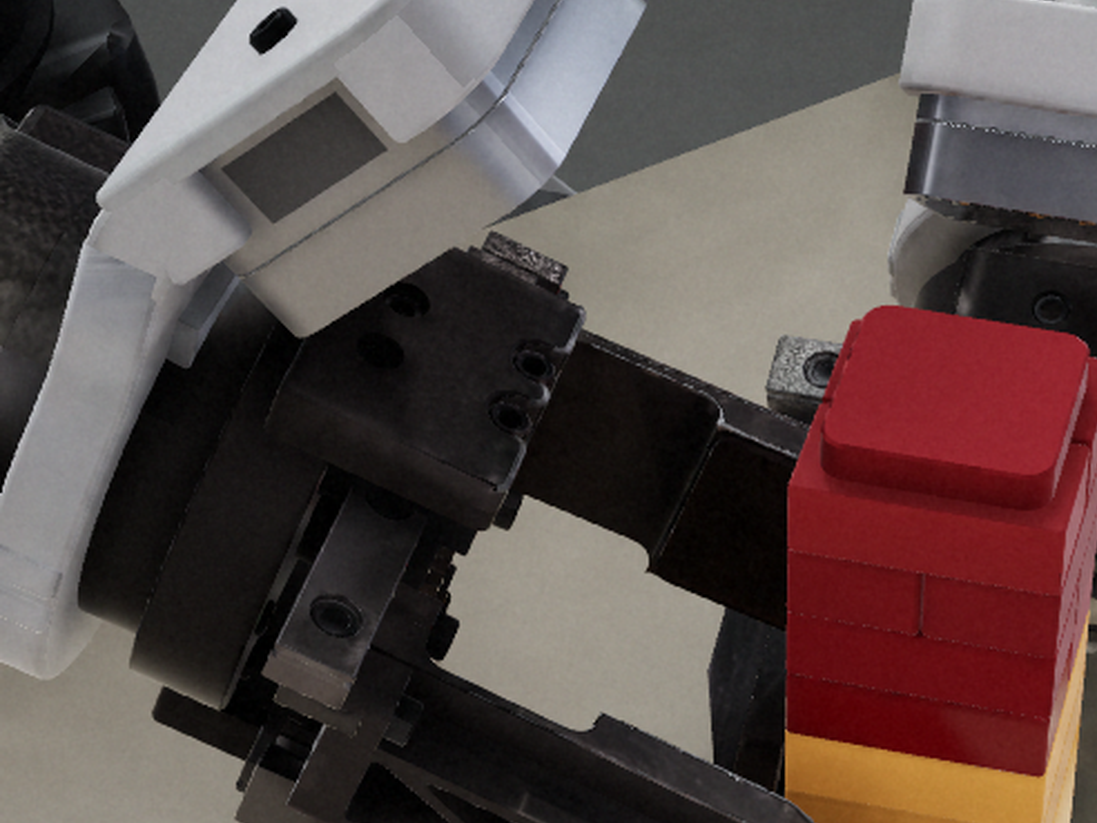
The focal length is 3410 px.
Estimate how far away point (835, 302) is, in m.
0.59
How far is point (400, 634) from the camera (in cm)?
38.5
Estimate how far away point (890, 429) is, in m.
0.38
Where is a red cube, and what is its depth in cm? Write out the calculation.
Position in the image: (997, 569)
Edges: (905, 753), (975, 319)
Size in pixels = √((975 - 905)² + (753 - 319)²) = 440 px
Actual size ≈ 5.2 cm
Distance = focal length · actual size / size in pixels = 3410 · 5.2 / 440 = 40.3 cm
